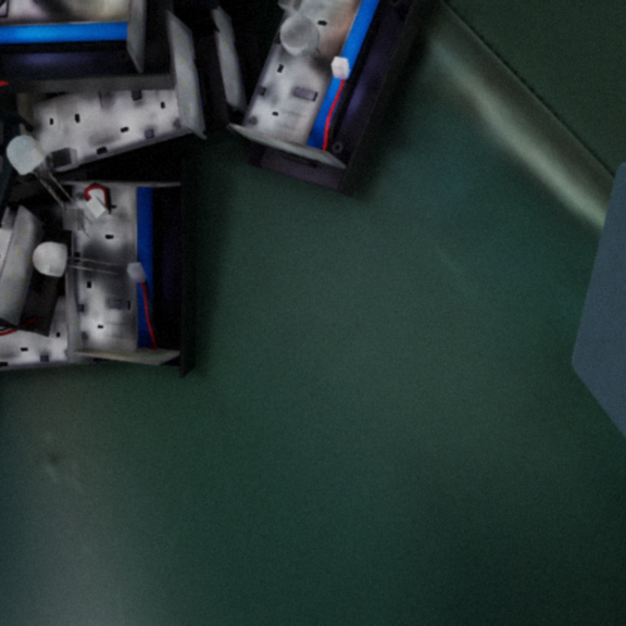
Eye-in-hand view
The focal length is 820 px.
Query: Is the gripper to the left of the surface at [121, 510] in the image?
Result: no
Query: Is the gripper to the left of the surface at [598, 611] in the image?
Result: yes
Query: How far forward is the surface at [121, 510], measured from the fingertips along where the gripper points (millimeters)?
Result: Looks like 202 mm.
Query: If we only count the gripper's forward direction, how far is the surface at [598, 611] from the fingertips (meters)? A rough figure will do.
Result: Around 0.12 m forward.
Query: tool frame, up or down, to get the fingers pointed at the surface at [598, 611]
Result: Move down.
